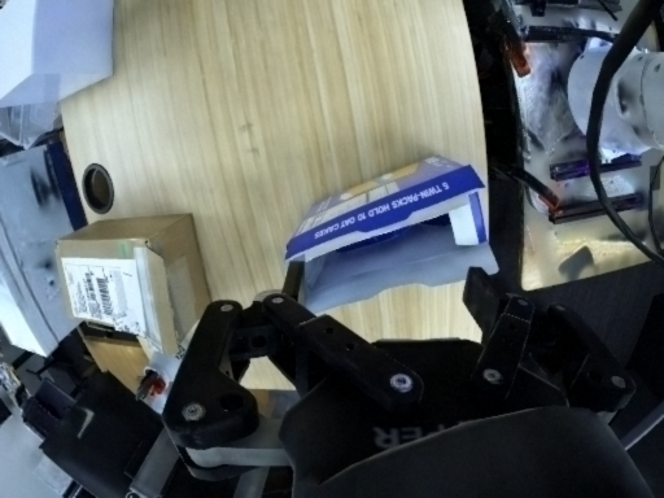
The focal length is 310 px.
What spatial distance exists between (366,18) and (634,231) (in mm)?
624

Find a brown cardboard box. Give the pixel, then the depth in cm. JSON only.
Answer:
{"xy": [162, 280], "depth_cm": 33.9}

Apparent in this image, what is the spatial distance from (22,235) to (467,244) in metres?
0.880

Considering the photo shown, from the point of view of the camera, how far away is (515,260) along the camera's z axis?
127.8 cm

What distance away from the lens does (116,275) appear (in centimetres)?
35.1

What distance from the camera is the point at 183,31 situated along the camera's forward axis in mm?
325

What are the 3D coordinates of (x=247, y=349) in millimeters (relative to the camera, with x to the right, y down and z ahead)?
(-32, 38, 109)

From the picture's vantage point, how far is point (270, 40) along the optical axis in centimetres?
32.6

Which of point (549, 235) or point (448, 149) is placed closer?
point (448, 149)

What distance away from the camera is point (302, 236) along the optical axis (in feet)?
0.895

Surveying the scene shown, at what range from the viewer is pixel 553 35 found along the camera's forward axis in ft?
0.946

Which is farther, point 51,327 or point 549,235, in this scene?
point 51,327

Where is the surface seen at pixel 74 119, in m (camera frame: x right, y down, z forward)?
(-0.466, -0.234, 0.389)

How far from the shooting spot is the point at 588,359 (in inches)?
2.93

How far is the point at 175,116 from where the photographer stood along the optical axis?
14.80 inches

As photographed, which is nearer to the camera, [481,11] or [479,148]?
[479,148]

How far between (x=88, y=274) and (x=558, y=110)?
75.0cm

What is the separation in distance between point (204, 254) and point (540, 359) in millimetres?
457
